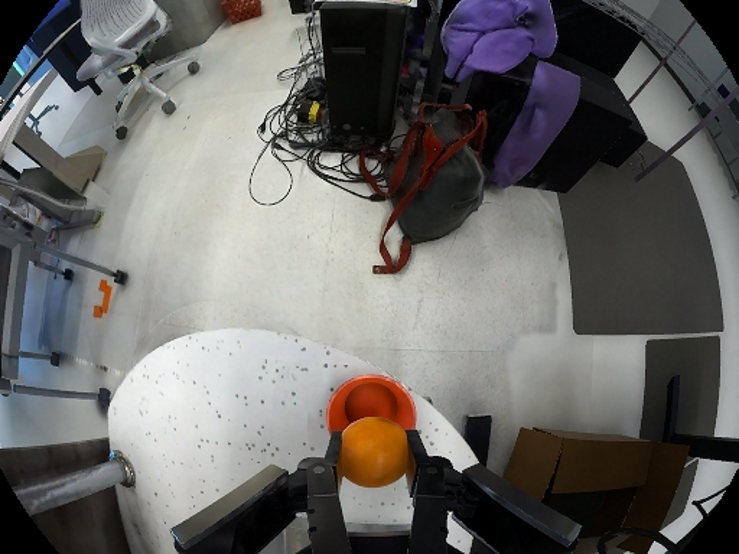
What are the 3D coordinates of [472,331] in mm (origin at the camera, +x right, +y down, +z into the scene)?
(297, 156, 780)

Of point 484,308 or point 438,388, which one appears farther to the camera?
point 484,308

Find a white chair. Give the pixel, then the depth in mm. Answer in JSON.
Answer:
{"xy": [150, 72], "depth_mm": 966}

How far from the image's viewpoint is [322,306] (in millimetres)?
801

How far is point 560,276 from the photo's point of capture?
82.3 centimetres

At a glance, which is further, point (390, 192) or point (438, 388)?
point (390, 192)

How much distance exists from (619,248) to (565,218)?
1.024ft

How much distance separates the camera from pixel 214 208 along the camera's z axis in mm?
895

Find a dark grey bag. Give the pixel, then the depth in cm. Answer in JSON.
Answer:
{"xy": [430, 204], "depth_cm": 64.5}

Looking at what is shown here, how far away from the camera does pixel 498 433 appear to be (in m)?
0.69

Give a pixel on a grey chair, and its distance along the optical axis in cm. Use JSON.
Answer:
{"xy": [117, 280], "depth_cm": 77.5}

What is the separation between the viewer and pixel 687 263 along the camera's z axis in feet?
2.75

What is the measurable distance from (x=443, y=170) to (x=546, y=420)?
2.593 feet

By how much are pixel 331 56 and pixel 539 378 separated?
1.08 metres

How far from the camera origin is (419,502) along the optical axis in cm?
7.5

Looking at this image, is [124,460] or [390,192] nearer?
[124,460]

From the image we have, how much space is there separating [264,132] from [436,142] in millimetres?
752

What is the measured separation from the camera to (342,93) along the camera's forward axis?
69.8 centimetres

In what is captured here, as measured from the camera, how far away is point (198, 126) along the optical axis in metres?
1.02

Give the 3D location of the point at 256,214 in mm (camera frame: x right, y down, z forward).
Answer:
(-376, -208, 884)

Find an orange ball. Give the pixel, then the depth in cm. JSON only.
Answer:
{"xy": [375, 459], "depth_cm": 11.8}
